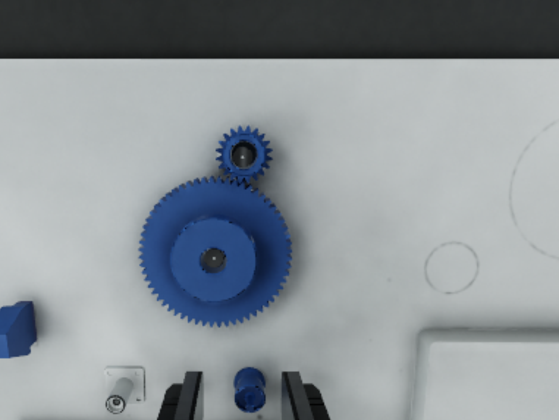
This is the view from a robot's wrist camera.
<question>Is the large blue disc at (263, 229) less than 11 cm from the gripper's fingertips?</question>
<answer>yep</answer>
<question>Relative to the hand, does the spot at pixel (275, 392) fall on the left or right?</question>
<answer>right</answer>
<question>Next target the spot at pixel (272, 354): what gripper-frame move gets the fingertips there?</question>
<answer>right 1.3 cm / up 1.0 cm / forward 2.0 cm</answer>
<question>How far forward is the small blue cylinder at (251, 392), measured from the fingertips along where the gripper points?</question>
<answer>0.7 cm</answer>
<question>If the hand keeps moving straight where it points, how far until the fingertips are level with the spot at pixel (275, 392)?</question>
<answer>2.0 cm</answer>
